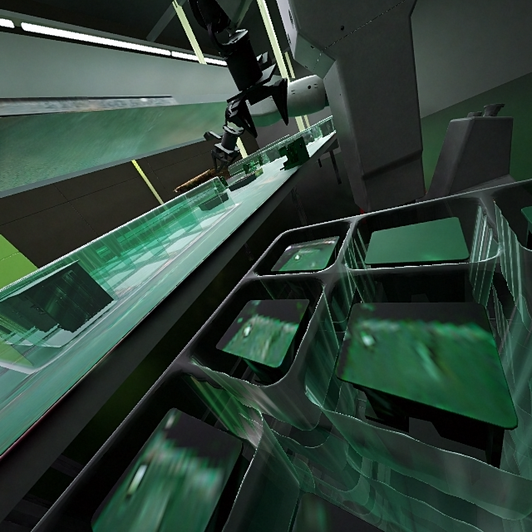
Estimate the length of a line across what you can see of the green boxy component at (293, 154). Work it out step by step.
True size ~ 5.6 cm
Endpoints: (290, 143), (297, 165)
Size in pixels = sqrt((297 - 290)**2 + (165 - 143)**2) = 23 px
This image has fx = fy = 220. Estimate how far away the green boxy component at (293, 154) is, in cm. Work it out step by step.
Depth = focal length * true size / size in pixels = 220 * 5.6 / 23 = 53.6 cm
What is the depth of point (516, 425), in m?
0.07
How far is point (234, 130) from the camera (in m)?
0.86
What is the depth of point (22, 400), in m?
0.15
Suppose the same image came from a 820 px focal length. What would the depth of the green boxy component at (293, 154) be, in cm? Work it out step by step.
Depth = focal length * true size / size in pixels = 820 * 5.6 / 23 = 199.7 cm
